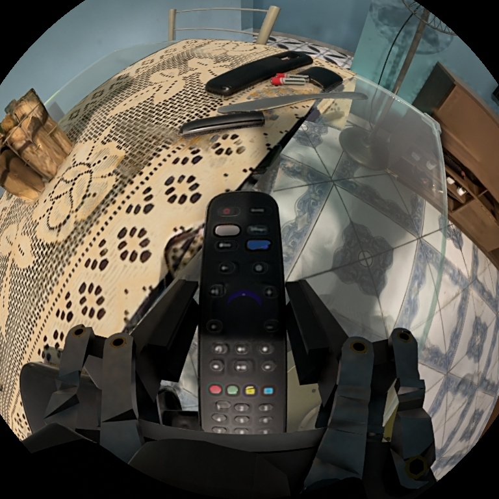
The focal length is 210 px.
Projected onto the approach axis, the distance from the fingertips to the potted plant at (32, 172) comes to 0.046 m.
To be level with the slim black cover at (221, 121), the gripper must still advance 0.087 m.
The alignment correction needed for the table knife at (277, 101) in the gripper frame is 0.035 m to the right and 0.161 m up.
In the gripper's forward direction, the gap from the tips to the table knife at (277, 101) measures 0.116 m.
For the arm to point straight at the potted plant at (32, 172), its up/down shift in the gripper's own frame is 0.108 m up.
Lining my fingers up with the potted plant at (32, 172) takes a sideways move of 0.248 m to the left.
